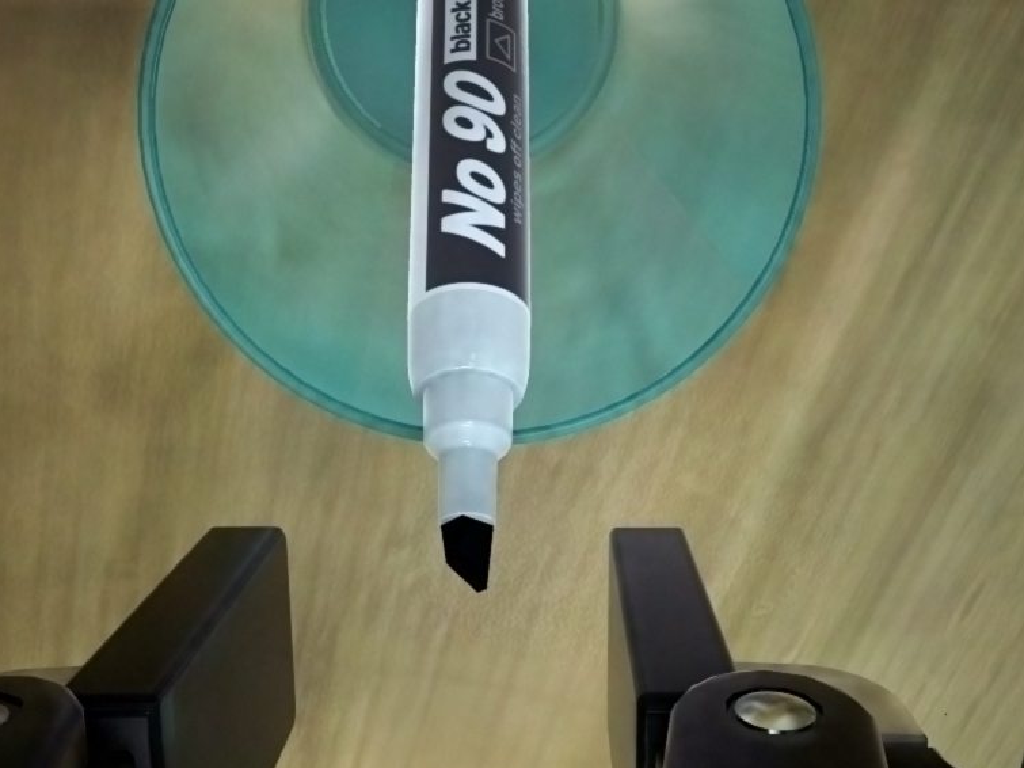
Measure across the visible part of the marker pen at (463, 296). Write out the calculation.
Physical size ≈ 1.6 cm
Edge pixels: (408, 296), (529, 296)
Size in the image = 529 − 408 = 121 px
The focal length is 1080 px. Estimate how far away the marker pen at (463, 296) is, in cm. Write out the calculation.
Distance from the camera = focal length × physical size ÷ size in the image = 1080 × 1.6 ÷ 121 = 14.3 cm
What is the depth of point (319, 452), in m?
0.237
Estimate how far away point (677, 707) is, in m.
0.062
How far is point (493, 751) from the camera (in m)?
0.290
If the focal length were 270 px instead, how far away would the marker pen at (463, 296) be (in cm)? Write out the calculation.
Distance from the camera = focal length × physical size ÷ size in the image = 270 × 1.6 ÷ 121 = 3.6 cm
